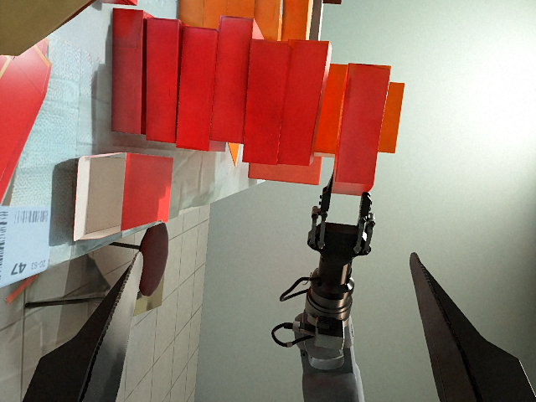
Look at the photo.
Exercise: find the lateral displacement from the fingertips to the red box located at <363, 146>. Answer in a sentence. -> The left-right offset of the red box located at <363, 146> with respect to the end effector is 4.5 inches to the right.
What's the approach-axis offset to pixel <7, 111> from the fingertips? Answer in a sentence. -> The gripper's remaining advance to be level with pixel <7, 111> is 8.9 inches.
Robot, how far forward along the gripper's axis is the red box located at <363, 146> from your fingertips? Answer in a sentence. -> Depth-wise, along the approach, the red box located at <363, 146> lies in front of the fingers by 12.8 inches.
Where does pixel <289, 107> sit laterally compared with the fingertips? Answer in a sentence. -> The left/right displacement of pixel <289, 107> relative to the tool tip is 1.0 inches to the right.
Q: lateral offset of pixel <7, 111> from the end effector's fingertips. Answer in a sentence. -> Measured sideways from the fingers, the position of pixel <7, 111> is 8.9 inches to the left.
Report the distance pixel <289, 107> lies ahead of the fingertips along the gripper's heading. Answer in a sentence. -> Only counting the approach direction, pixel <289, 107> is forward of the fingertip plane by 14.6 inches.
